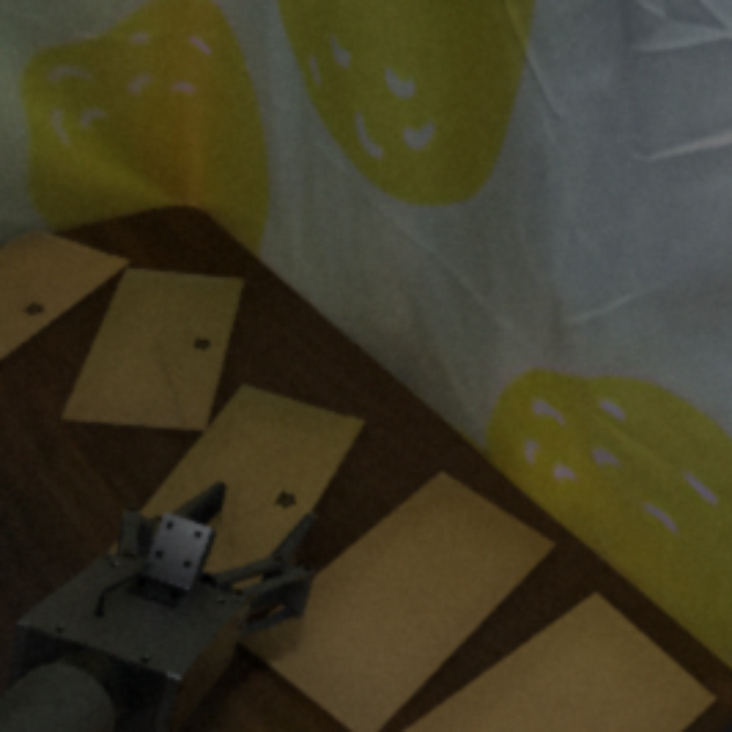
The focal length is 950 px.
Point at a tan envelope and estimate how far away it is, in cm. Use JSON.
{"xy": [163, 352], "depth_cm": 79.3}
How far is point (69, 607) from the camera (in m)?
0.46
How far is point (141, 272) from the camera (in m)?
0.88
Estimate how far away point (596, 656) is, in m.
0.63
